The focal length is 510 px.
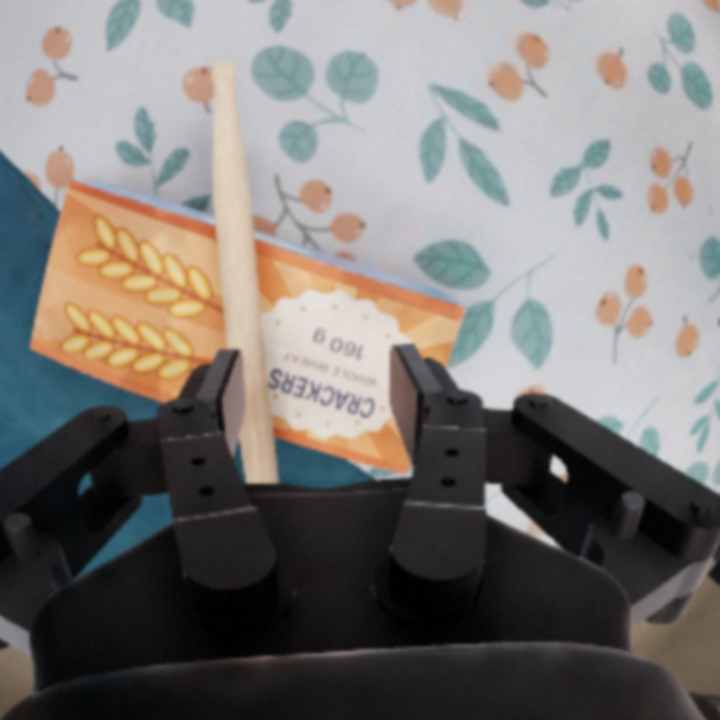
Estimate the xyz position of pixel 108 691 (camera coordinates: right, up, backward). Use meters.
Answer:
(-0.016, -0.025, -0.028)

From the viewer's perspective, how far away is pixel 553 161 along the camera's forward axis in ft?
0.88

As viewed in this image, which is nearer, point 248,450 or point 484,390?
point 248,450

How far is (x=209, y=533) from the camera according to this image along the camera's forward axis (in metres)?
0.07

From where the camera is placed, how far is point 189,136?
0.24 metres

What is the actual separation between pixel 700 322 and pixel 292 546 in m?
0.35

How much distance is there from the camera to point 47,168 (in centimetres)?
23.0

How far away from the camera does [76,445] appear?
0.09 m

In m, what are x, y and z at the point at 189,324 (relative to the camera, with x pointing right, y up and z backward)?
(-0.076, 0.014, -0.219)

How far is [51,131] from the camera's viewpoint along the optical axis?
0.734 feet

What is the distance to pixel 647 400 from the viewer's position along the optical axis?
32.6 centimetres

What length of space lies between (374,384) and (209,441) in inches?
5.94

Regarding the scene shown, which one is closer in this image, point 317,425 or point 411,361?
point 411,361

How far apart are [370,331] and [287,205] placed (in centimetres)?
8.3

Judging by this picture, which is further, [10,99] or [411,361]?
[10,99]

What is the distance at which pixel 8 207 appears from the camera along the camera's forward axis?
0.23m

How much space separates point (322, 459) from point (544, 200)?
199mm

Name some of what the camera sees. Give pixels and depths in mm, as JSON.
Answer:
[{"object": "wooden stick", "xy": [232, 280], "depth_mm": 203}]
